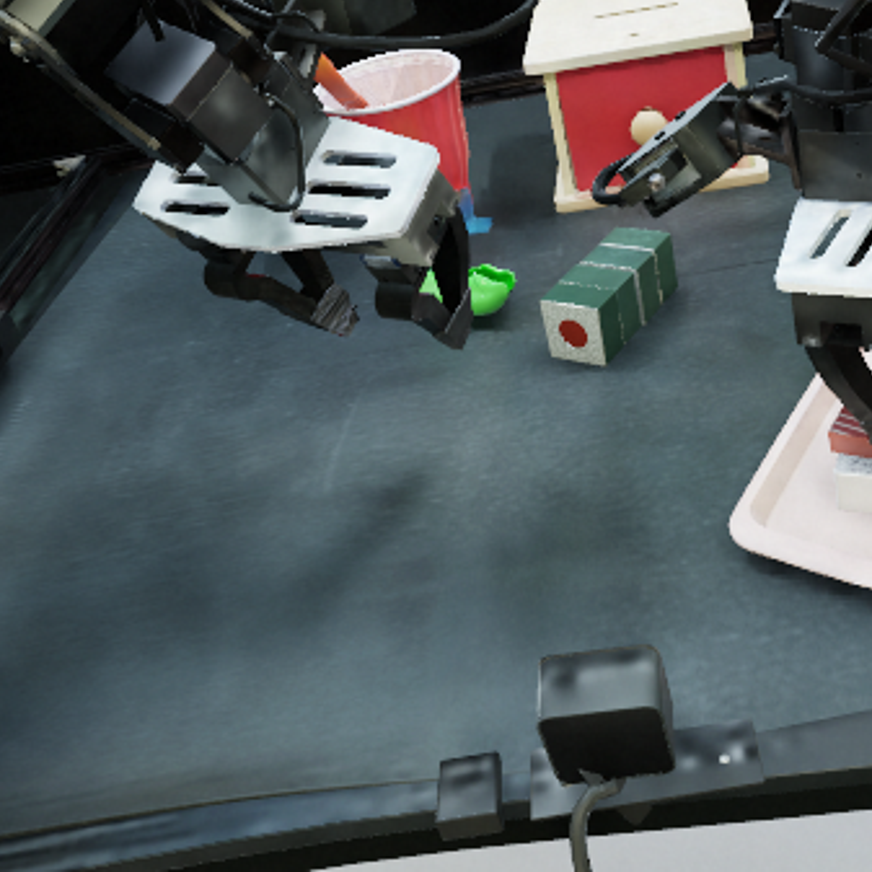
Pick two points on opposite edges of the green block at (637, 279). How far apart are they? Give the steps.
Real size ≈ 4.5 cm
Edges: (604, 246), (659, 301)
Size in the image = √((659 - 604)² + (301 - 246)²) = 78 px
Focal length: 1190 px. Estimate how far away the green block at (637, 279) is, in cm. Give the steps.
Depth = focal length · real size / size in the image = 1190 · 4.5 / 78 = 68.7 cm
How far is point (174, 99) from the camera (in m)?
0.413
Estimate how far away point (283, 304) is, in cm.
56.8
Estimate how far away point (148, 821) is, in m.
0.457
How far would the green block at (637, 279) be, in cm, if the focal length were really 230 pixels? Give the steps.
Depth = focal length · real size / size in the image = 230 · 4.5 / 78 = 13.3 cm
